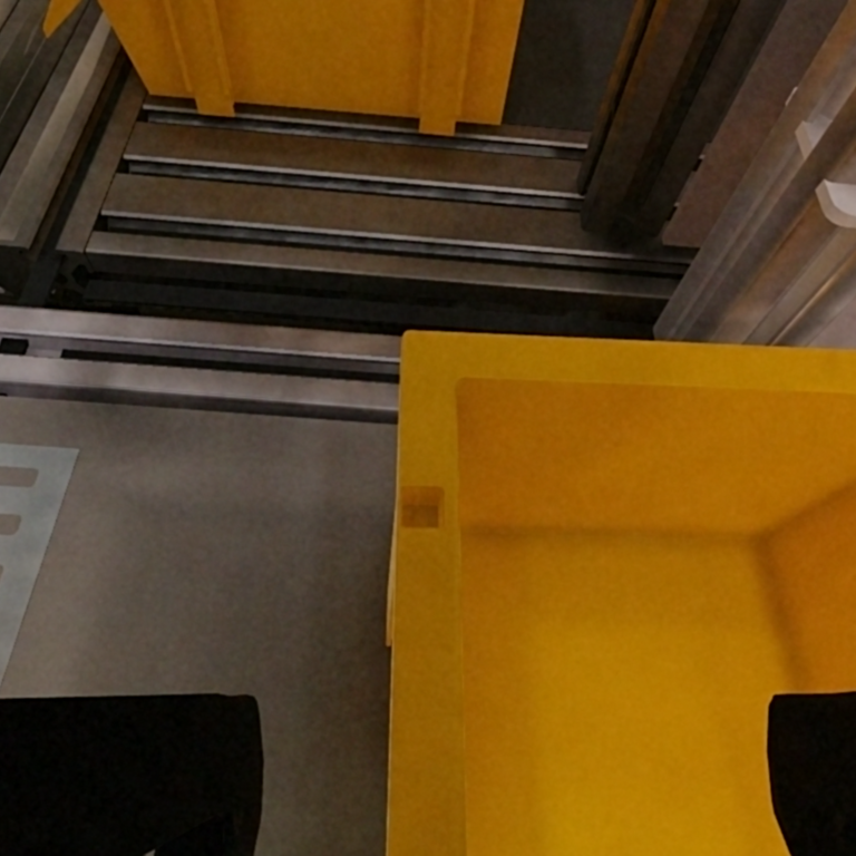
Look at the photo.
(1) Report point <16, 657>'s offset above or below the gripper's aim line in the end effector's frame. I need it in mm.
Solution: down by 19 mm
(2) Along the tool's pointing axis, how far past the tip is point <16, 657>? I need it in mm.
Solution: 88 mm
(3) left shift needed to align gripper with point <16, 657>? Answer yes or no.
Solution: yes
